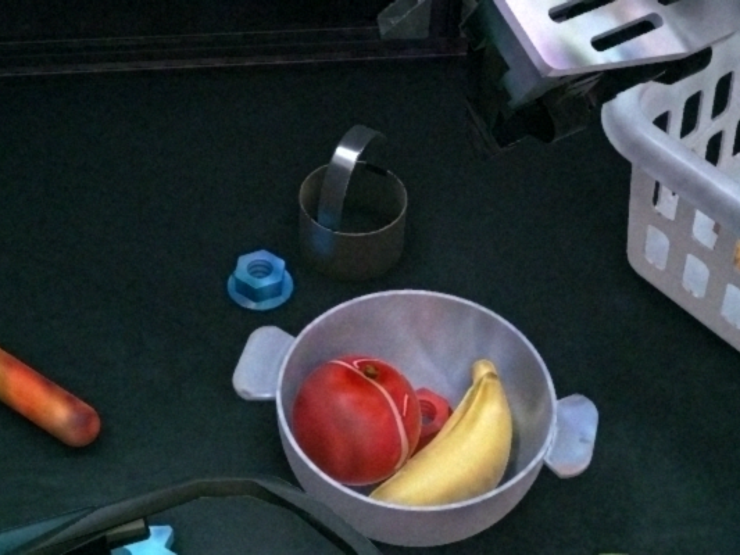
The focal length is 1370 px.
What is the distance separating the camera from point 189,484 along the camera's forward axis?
0.216 m

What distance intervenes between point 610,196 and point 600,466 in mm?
183

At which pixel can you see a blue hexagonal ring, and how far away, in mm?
[245,286], 679 mm

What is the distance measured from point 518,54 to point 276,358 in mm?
200

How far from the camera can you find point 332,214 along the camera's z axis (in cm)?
66.9

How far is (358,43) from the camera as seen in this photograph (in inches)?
31.68

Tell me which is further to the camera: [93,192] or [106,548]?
[93,192]

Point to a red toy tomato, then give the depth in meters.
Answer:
(363,404), 0.571 meters

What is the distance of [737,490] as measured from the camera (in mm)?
622

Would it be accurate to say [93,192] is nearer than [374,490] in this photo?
No

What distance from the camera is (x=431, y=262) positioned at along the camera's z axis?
0.711 metres

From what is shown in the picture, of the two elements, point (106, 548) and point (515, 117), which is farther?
point (515, 117)

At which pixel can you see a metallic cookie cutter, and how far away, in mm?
(378, 246), 685 mm

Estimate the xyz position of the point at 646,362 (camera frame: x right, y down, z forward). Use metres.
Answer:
(0.136, 0.042, 0.672)

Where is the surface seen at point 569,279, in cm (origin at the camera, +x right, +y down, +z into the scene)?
(10.4, 0.1, 70.8)

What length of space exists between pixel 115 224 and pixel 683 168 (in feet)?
0.975

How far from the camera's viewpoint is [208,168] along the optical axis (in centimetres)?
75.3

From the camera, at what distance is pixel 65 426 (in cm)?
61.0

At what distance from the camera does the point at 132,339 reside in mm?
668

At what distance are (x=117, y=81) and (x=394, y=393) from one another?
31.8cm
